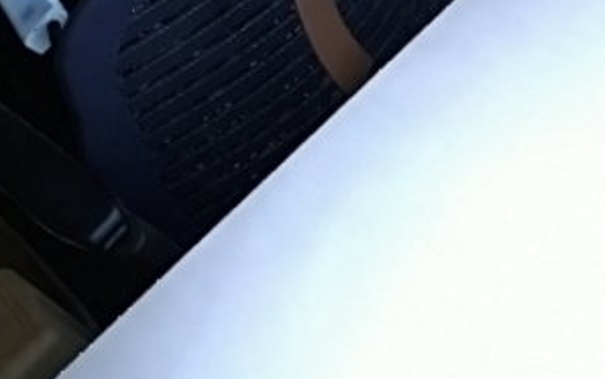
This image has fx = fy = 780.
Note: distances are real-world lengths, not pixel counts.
straight-line distance the spot at (347, 204) to the spot at (7, 375):
290 millimetres.
the spot at (418, 247) camera distance:
391 millimetres.
range to the black office chair at (56, 190):
595 millimetres.
the spot at (7, 375) rearward offset from the spot at (471, 249):
159 millimetres.
